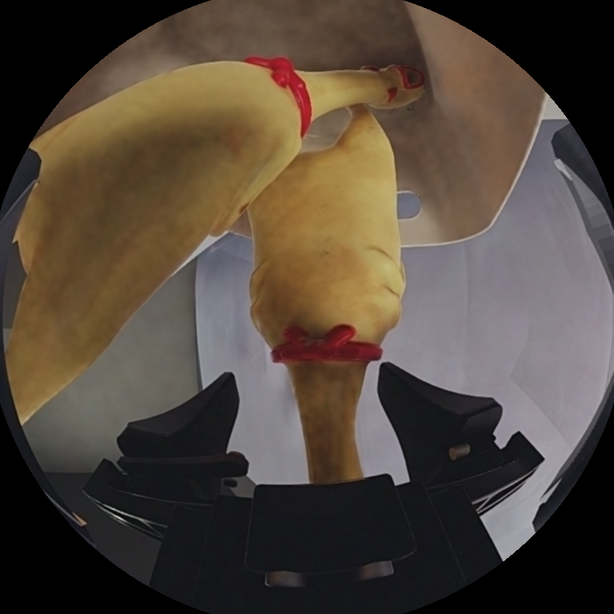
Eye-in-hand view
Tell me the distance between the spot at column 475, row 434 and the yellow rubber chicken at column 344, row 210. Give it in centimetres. 9.9 cm
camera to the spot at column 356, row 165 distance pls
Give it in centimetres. 8.6 cm
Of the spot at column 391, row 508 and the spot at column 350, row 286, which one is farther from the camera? the spot at column 350, row 286
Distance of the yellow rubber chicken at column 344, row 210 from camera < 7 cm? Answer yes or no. no
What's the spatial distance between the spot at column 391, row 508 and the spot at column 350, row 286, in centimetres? 6.9 cm
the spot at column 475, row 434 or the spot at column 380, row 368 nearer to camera the spot at column 475, row 434
